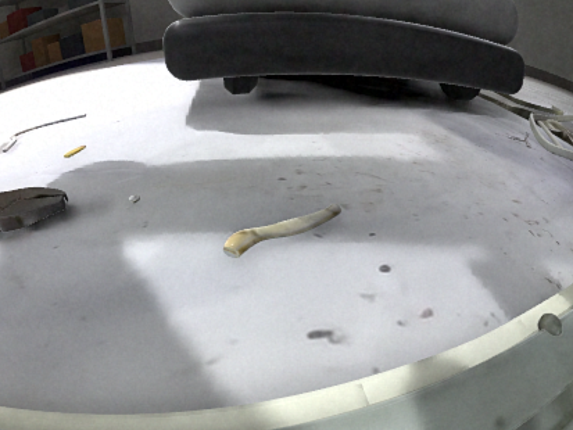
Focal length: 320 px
The camera's distance to the point at x=301, y=190 is greater than its distance to the bent cream stick located at x=255, y=236 by 5 centimeters.
As for the red handled pliers located at x=27, y=210 and the point at x=326, y=393, the farther away is the red handled pliers located at x=27, y=210.
In this photo, of the point at x=346, y=35 and the point at x=412, y=182, the one closer to the camera is the point at x=412, y=182.
Between the point at x=190, y=389 and the point at x=305, y=6, the more distant from the lens is the point at x=305, y=6.
